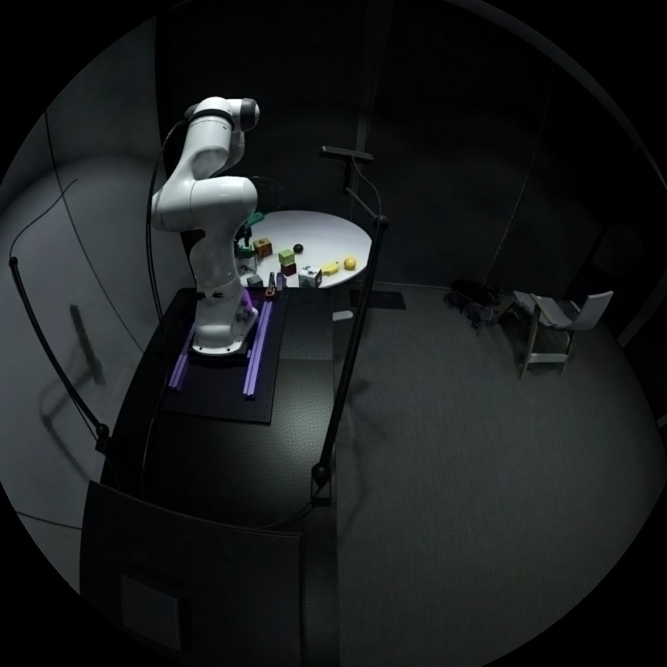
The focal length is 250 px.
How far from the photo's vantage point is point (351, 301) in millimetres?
2171

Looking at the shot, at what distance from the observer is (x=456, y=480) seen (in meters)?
1.21

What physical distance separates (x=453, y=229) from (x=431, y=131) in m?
0.89

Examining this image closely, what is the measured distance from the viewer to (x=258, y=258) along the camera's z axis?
1229 mm

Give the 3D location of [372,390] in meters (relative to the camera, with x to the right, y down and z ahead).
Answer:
(0.259, 0.375, 1.610)

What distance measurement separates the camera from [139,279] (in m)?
1.30

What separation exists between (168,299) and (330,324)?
1.63 meters

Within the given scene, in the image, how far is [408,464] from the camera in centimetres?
128.5

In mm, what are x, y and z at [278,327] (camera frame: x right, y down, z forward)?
(-160, -16, 721)

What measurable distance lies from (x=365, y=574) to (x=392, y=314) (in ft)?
6.25

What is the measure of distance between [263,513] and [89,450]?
1.23 m

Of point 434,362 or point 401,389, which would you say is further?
point 434,362

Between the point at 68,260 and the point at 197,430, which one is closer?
the point at 197,430

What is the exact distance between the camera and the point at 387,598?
0.74m

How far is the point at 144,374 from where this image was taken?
1.917ft

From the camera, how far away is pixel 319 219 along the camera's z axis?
1613 millimetres
